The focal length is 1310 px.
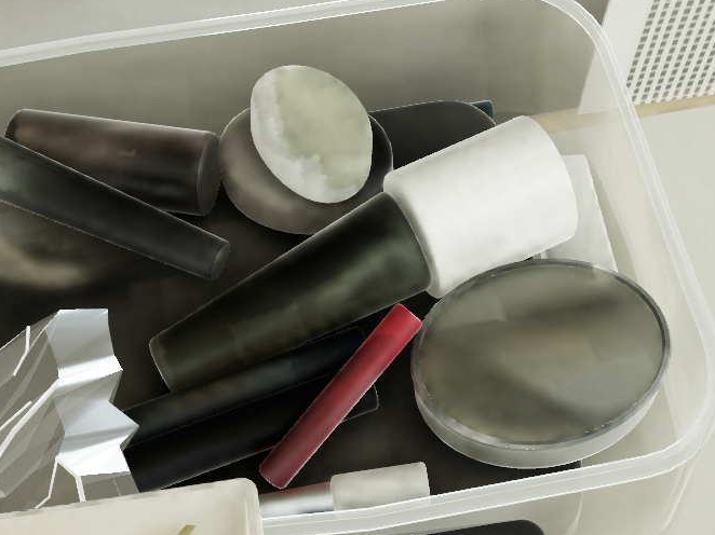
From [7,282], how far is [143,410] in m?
0.06

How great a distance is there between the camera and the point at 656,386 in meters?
0.28

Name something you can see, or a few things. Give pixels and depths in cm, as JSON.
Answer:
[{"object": "tube", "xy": [436, 214], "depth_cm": 29.7}, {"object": "round compact", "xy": [545, 341], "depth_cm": 29.3}, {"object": "red cosmetic stick", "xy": [382, 345], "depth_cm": 28.7}]

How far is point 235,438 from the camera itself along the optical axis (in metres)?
0.29

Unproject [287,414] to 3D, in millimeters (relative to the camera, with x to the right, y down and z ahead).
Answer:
(-16, 33, 293)

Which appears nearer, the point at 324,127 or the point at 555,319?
the point at 555,319

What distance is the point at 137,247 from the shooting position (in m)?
0.31

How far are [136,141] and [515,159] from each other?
0.10 meters

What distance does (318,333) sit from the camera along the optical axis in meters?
0.31

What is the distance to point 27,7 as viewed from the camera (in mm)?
345

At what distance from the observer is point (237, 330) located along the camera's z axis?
298 mm

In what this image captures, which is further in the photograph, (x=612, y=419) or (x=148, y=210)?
(x=148, y=210)

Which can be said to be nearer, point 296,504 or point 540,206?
point 296,504

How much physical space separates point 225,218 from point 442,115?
2.66 inches

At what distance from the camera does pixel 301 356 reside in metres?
0.30

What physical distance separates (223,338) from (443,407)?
54 mm

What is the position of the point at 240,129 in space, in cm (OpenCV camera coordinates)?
(-3.0, -3.5, 33.7)

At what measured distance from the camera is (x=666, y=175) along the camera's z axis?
36.2 centimetres
